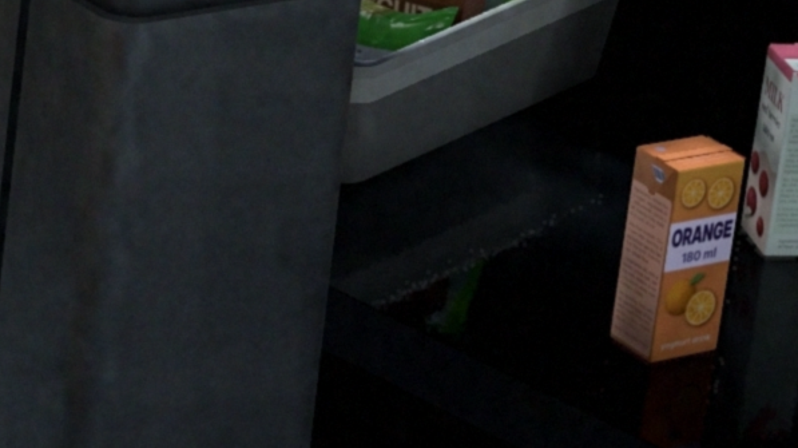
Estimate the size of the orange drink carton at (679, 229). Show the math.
Physical span ≈ 12.7 cm
Opposite edges: (660, 360), (693, 136)
Span in pixels = √((693 - 660)² + (360 - 136)²) = 226 px
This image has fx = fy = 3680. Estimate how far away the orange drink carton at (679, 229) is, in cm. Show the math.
Distance = focal length · physical span / span in pixels = 3680 · 12.7 / 226 = 206.8 cm
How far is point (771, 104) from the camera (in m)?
2.219
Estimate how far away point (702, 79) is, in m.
2.505
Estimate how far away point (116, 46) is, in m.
1.687
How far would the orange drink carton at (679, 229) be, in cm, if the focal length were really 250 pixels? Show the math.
Distance = focal length · physical span / span in pixels = 250 · 12.7 / 226 = 14.0 cm
